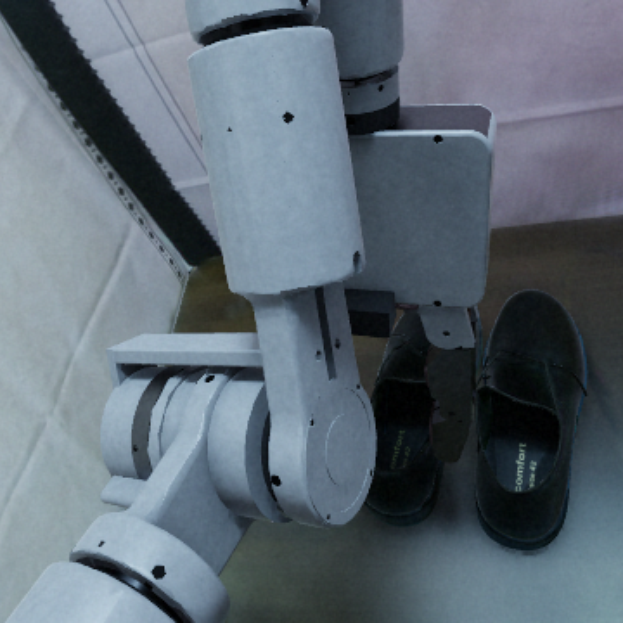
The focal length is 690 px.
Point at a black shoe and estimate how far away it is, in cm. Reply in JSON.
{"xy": [535, 324], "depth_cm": 69.3}
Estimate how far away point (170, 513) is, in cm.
35.2
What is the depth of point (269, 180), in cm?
32.0
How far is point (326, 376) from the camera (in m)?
0.364
